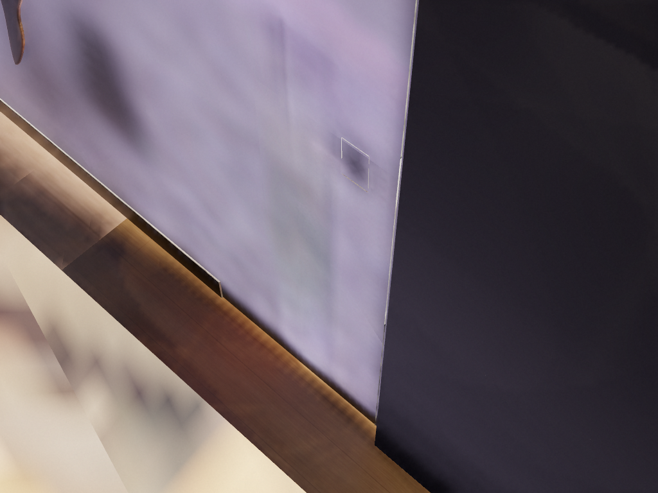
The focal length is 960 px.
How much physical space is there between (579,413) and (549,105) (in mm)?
762

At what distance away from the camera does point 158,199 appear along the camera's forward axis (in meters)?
3.035

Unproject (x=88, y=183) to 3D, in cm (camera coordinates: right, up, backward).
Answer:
(-86.1, 22.4, -344.5)

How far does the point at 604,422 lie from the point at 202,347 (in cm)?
156.7

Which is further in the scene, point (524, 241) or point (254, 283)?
point (254, 283)

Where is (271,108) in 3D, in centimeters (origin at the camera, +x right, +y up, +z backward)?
(-12.6, 30.1, -210.3)

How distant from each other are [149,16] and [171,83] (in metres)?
0.203

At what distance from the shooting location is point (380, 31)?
64.58 inches

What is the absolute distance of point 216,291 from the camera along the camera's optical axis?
3.197 metres

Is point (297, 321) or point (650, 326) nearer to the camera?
point (650, 326)

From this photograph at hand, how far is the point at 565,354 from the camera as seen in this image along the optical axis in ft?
5.884

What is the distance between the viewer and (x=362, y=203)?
2087 millimetres

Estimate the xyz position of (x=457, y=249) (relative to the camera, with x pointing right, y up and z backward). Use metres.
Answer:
(0.244, -0.005, -1.825)

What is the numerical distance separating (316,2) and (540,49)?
53.4 centimetres

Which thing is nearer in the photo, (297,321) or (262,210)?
(262,210)

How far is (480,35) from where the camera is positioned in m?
1.391

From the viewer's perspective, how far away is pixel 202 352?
3.097m

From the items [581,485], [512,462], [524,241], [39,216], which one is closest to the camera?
[524,241]

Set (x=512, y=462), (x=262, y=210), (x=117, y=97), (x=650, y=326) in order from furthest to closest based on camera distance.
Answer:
(x=117, y=97), (x=262, y=210), (x=512, y=462), (x=650, y=326)

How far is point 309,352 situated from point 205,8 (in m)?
1.265

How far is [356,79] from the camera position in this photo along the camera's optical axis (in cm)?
179.0

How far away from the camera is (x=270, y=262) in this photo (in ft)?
8.848

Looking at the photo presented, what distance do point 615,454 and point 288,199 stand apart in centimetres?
95.7
